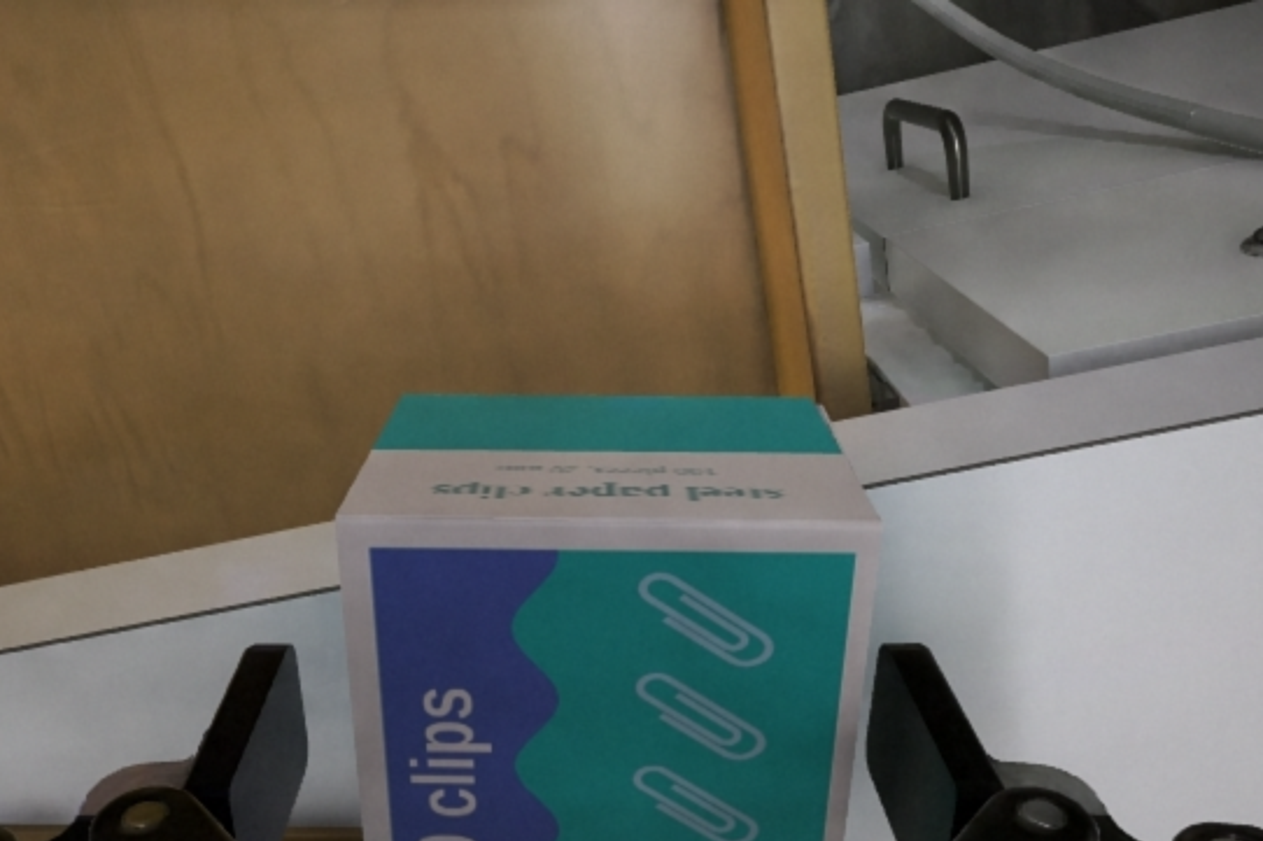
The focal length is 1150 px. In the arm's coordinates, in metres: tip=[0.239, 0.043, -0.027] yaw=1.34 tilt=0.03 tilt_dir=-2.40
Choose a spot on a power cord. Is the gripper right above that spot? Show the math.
Power cord: at (1077, 87)
Spot straight below the gripper: (585, 575)
Offset right in the image ≈ 0.198 m
Offset up in the image ≈ 0.071 m
Image right, in the arm's axes = (cos(yaw), sin(yaw)) = (cos(1.34), sin(1.34)) = (0.229, 0.973)
Image up, in the arm's axes = (-sin(yaw), cos(yaw)) = (-0.973, 0.229)
Move = offset right × image right + offset up × image up = 0.198 × (0.229, 0.973) + 0.071 × (-0.973, 0.229) = (-0.024, 0.209) m
New position = tip + move = (0.239, 0.043) + (-0.024, 0.209) = (0.215, 0.252) m
Distance to move = √((-0.024)² + 0.209²) = 0.210 m
Lined up (within 0.02 m)? 0.210 ≥ 0.02, so no
